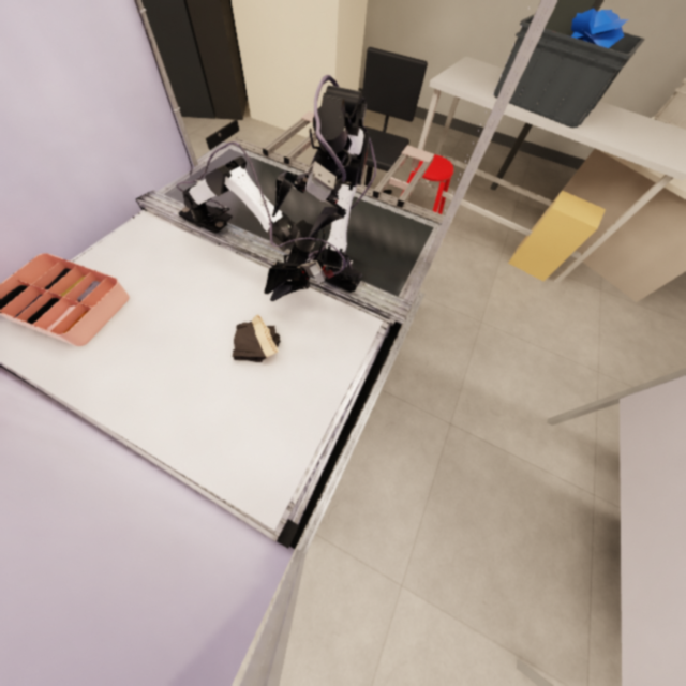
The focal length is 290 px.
* **closer to camera (the surface at x=219, y=225 vs the pink compartment box at pixel x=79, y=334):** pink compartment box at pixel x=79, y=334
* **depth of the surface at x=662, y=628 (m):** 0.80
* **distance the surface at x=548, y=490 to the pink compartment box at pixel x=79, y=334 (m):** 2.13
* **the surface at x=548, y=490 camera distance (m):** 1.51
